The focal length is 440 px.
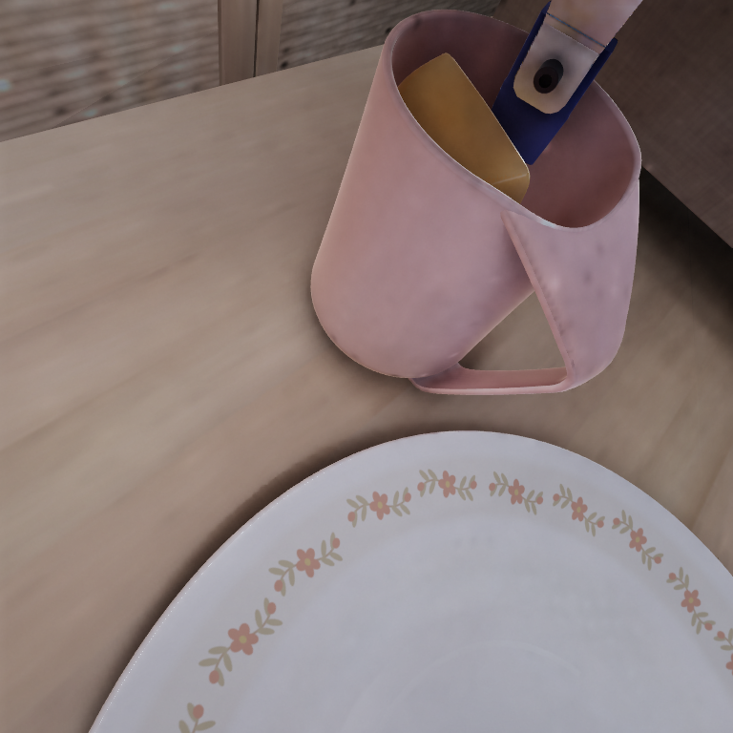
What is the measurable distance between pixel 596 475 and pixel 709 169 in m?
0.175

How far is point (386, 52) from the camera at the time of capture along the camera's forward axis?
0.109 meters

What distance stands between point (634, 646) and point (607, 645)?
0.011 meters

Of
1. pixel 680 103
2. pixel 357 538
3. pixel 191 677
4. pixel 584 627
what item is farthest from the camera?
pixel 680 103

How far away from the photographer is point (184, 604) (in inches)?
4.66

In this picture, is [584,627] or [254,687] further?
[584,627]

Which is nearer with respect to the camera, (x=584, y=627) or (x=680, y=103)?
(x=584, y=627)

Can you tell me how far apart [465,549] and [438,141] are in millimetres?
134

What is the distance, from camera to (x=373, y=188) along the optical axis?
4.76 inches

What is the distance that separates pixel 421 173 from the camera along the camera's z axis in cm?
10.5

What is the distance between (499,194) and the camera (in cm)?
9.9

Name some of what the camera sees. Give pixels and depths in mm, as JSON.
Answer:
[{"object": "pink cup", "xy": [411, 304], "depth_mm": 140}]

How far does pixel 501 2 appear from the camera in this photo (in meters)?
0.252

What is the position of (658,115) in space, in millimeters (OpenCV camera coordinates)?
(152, -131, 229)

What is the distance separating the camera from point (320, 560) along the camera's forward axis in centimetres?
13.7

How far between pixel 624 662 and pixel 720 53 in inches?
10.41

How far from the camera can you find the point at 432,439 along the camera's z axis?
0.528ft

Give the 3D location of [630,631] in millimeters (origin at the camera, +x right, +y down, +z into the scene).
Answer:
(100, 100, 166)
